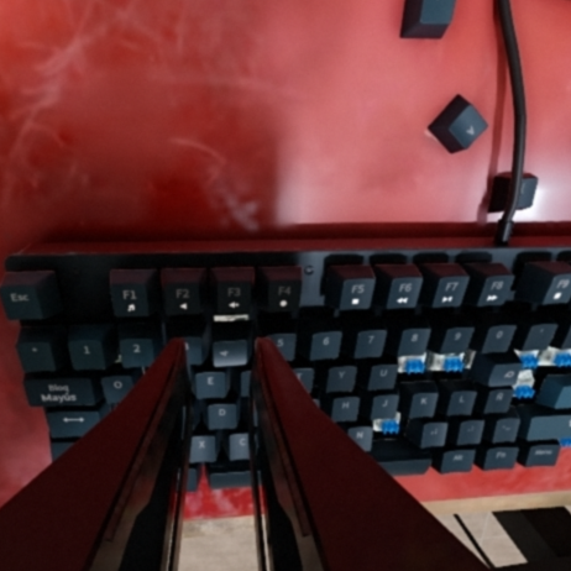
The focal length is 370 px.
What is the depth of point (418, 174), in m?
0.174
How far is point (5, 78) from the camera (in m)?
0.145
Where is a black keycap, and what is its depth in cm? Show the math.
Position in the image: (422, 22)
Edge pixels: (404, 4), (453, 11)
Size in pixels = √((453 − 404)² + (11 − 4)²) = 49 px
Real size ≈ 1.8 cm
Distance from the camera = focal length × real size / size in pixels = 370 × 1.8 / 49 = 13.6 cm
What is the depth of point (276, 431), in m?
0.061
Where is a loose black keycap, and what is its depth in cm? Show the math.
Position in the image: (460, 118)
Edge pixels: (442, 110), (473, 141)
Size in pixels = √((473 − 442)² + (141 − 110)²) = 44 px
Real size ≈ 1.9 cm
Distance from the camera = focal length × real size / size in pixels = 370 × 1.9 / 44 = 16.0 cm
